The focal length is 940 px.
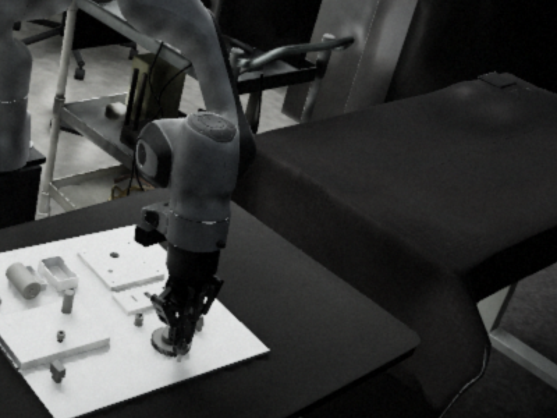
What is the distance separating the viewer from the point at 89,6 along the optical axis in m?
2.587

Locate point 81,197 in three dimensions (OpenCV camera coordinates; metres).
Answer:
(-0.628, -0.038, 2.963)

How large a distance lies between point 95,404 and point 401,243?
84.6 centimetres

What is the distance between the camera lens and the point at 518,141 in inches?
98.99

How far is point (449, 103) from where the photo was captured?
8.670ft

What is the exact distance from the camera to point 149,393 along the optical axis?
1340 mm

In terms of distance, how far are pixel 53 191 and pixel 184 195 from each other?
68.23 inches

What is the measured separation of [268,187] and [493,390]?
3.933 ft

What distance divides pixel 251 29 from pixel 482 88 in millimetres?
773

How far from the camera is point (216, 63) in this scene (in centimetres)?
137.4

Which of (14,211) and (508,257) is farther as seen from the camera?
(508,257)

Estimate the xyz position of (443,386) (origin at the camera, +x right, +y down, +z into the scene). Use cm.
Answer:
(33.6, 36.3, 195.6)

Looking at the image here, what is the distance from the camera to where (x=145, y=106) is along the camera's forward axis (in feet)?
9.243

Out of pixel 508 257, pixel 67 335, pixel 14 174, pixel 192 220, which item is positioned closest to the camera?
pixel 192 220

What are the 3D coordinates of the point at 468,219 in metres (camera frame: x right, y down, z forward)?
(0.411, 0.023, 2.086)

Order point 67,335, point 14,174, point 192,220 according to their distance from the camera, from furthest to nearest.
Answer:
point 14,174 → point 67,335 → point 192,220

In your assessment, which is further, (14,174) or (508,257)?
(508,257)

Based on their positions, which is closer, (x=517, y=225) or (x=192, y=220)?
(x=192, y=220)

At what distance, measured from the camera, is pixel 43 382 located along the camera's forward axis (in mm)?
1296

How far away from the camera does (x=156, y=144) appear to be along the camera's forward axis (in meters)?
1.293

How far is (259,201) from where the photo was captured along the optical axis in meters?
2.155

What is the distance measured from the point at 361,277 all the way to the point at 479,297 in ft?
0.822

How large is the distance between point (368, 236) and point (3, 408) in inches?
37.57
